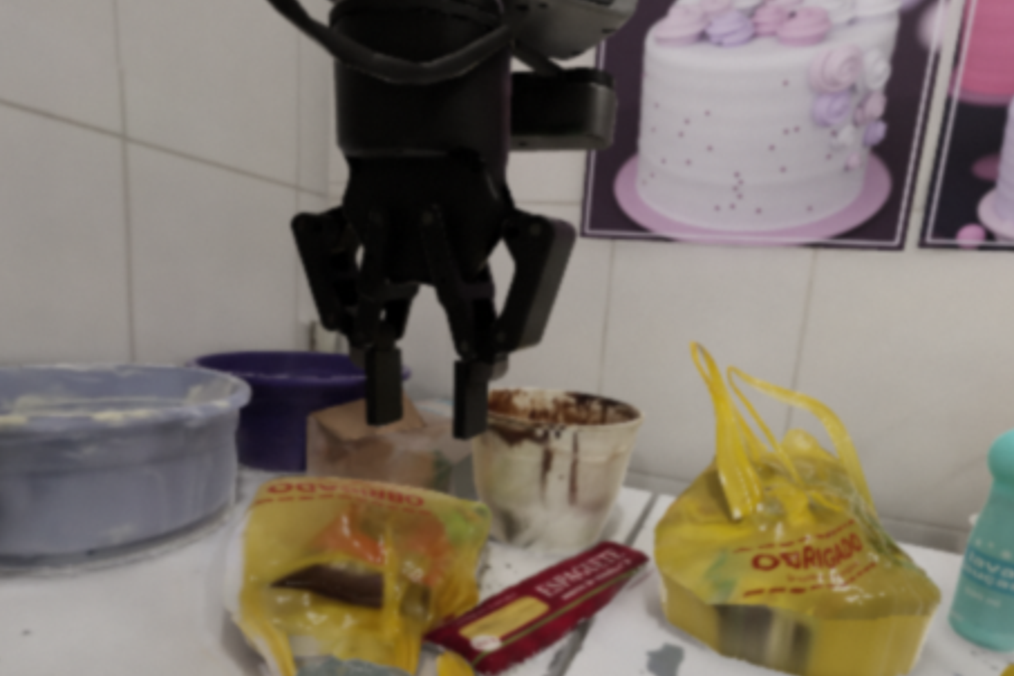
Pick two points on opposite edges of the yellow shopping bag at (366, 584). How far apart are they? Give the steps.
True size ≈ 20.1 cm
Endpoints: (226, 572), (478, 595)
Size in pixels = √((478 - 226)² + (595 - 572)²) = 253 px
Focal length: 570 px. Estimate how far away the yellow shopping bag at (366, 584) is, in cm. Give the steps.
Distance from the camera = focal length · true size / size in pixels = 570 · 20.1 / 253 = 45.3 cm
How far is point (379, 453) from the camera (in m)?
0.730
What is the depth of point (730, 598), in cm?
46.9
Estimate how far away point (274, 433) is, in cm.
76.4
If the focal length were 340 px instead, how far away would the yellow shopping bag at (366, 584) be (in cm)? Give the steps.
Distance from the camera = focal length · true size / size in pixels = 340 · 20.1 / 253 = 27.0 cm
